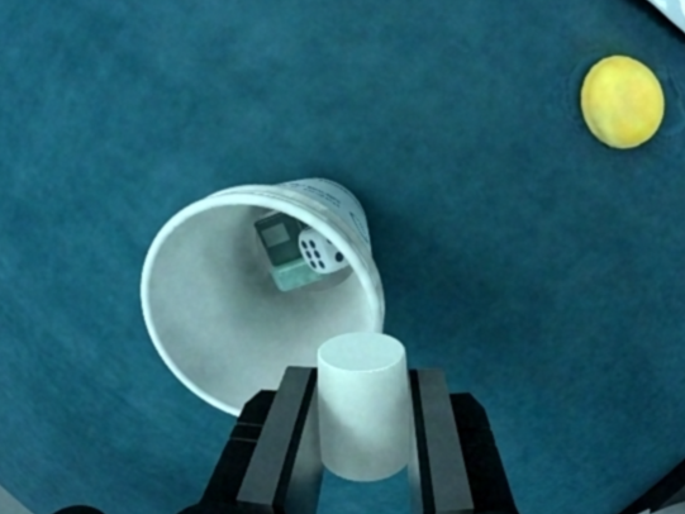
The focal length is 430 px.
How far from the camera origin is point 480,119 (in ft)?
0.621

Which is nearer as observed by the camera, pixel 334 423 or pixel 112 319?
pixel 334 423

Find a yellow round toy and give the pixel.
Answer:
(617, 122)

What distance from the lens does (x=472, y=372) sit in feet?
0.765

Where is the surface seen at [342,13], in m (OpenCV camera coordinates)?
(-0.002, -0.114, 0.181)

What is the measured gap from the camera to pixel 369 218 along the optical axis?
8.34 inches

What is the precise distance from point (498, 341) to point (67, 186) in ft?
0.890

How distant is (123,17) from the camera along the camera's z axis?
0.193 meters

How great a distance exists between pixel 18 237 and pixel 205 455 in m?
0.204

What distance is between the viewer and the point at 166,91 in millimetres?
204

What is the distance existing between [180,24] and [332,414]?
206mm

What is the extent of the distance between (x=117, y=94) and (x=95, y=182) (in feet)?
0.176

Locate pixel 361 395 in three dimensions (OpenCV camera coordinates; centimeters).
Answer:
(0.3, 2.3, 7.0)

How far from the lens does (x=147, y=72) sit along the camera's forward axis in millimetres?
201

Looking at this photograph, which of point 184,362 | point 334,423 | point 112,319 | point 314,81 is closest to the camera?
point 334,423

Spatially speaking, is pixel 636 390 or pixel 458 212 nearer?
pixel 458 212

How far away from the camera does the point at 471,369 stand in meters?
0.233

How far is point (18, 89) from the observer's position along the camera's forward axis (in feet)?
0.700
